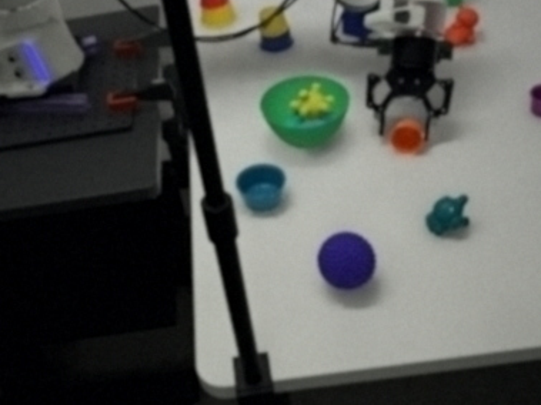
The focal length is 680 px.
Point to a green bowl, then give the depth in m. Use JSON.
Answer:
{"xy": [301, 136], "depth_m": 1.126}

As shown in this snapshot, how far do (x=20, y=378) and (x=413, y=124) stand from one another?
2.990 ft

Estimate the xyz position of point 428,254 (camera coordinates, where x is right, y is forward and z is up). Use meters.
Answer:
(0.225, 0.993, -0.074)

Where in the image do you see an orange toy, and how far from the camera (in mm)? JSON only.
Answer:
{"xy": [456, 34], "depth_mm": 1365}

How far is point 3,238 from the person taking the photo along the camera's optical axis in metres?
1.381

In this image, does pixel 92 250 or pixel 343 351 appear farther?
pixel 92 250

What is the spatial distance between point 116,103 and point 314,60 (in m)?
0.463

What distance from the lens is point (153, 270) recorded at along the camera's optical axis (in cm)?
131.8

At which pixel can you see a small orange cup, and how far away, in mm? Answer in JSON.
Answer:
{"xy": [400, 140], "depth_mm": 1172}

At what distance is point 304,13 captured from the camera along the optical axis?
1548 mm

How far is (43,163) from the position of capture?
1071 mm

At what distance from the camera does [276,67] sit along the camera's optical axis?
1395 millimetres

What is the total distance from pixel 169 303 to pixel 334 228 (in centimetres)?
44.1

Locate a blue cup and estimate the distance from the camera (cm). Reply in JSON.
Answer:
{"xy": [261, 193], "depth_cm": 111.9}

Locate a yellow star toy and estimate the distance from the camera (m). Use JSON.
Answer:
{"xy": [307, 109], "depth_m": 1.169}

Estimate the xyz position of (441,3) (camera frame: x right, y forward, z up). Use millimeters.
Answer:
(276, 1119, 323)

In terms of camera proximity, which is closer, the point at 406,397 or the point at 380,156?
the point at 380,156

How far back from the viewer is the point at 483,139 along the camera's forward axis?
116.6cm

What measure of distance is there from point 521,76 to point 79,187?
32.44 inches

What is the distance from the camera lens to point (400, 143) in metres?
1.168

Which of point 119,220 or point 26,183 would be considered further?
point 119,220

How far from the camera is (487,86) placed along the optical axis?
1273 millimetres
